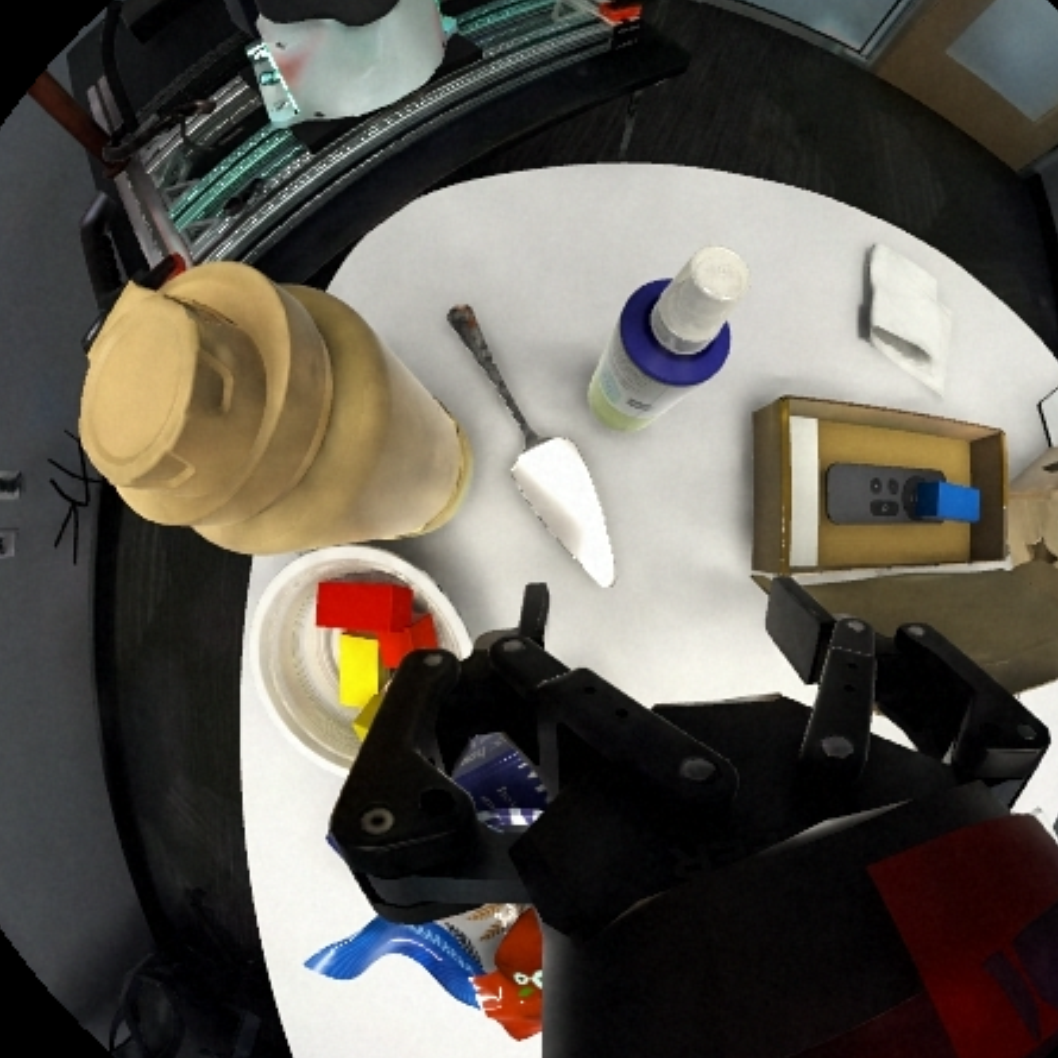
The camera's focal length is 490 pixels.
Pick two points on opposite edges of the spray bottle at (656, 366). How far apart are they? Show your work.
True size ~ 4.3 cm
Endpoints: (613, 333), (689, 392)
Size in pixels = sqrt((689 - 613)**2 + (392 - 333)**2) = 96 px
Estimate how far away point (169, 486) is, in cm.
7.5
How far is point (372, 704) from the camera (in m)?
0.277
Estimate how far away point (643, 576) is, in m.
0.338
